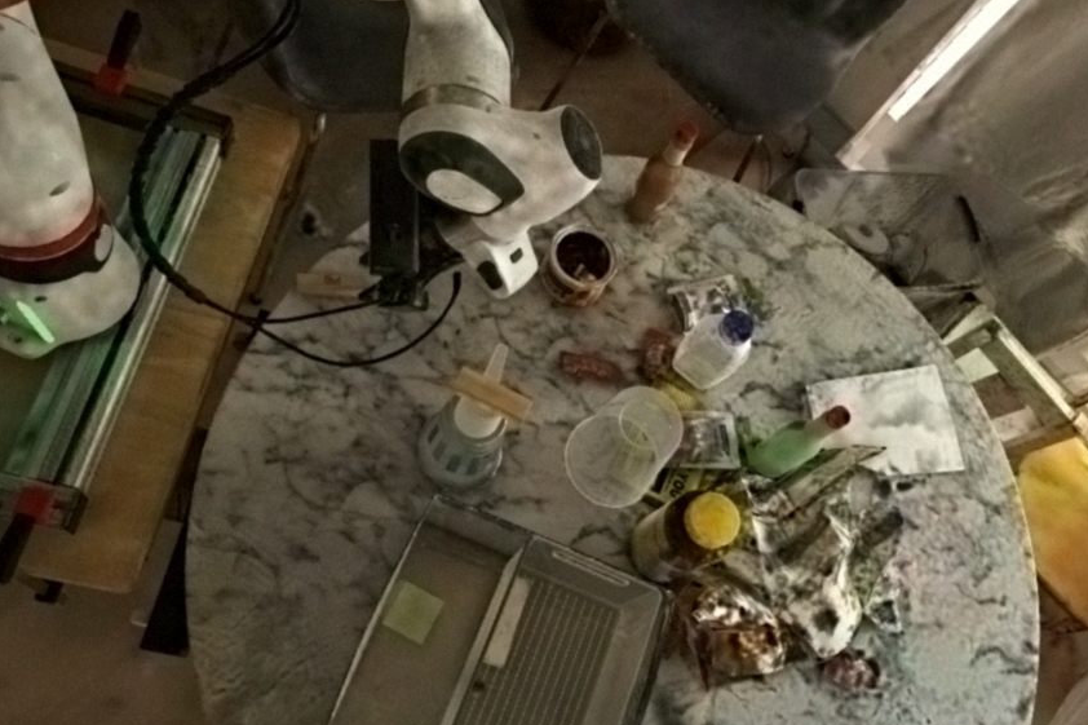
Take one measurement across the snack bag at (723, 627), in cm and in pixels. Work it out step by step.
Actual span ≈ 12.5 cm
Edge pixels: (706, 571), (738, 675)
Span in pixels = sqrt((738 - 706)^2 + (675 - 571)^2) = 109 px
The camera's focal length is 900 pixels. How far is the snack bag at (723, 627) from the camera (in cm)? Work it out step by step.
Distance from the camera = focal length * actual span / span in pixels = 900 * 12.5 / 109 = 103.2 cm
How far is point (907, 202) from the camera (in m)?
2.127
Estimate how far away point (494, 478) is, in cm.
102.8
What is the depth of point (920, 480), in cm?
120.6
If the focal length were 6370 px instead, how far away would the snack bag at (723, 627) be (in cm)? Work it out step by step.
Distance from the camera = focal length * actual span / span in pixels = 6370 * 12.5 / 109 = 730.5 cm
